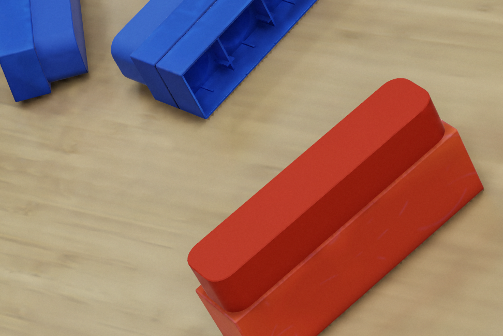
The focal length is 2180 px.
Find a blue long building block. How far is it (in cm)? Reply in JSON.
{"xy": [209, 56], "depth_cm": 105.7}
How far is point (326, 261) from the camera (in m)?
0.91
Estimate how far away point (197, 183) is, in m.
1.01
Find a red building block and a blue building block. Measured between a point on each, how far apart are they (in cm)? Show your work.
Red building block: pixel (285, 267), depth ≈ 89.5 cm
Blue building block: pixel (156, 38), depth ≈ 104.8 cm
Difference in the image plane ≈ 12.4 cm
Depth difference = 104.8 - 89.5 = 15.3 cm
Total distance = √(difference in the image plane² + depth difference²) = √(12.4² + 15.3²) = 19.7 cm
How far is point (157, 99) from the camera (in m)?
1.06
